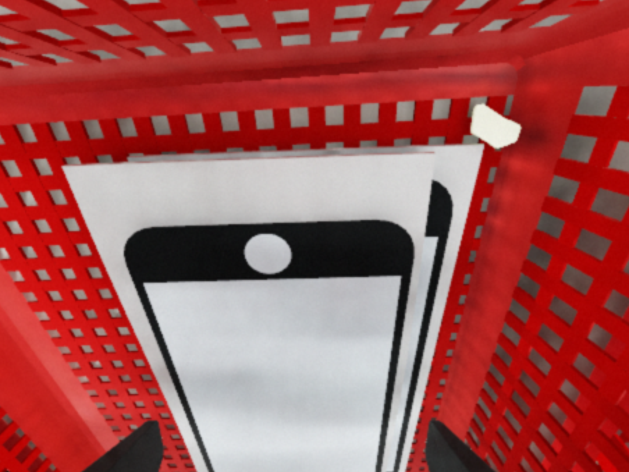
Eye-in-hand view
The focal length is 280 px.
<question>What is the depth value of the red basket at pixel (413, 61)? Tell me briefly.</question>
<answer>Around 6.0 cm.</answer>
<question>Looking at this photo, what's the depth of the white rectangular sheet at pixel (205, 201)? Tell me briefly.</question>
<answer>6.4 cm from the camera.</answer>
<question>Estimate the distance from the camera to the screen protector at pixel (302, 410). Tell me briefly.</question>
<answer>Roughly 9.8 cm from the viewpoint.</answer>
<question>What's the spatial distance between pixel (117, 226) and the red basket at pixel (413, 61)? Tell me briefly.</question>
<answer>Approximately 7.7 cm.</answer>
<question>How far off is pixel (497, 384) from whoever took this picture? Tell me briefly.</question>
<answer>Close to 8.3 cm.</answer>
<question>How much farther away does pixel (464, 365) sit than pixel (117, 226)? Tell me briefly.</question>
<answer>Roughly 3.1 cm farther from the camera.</answer>
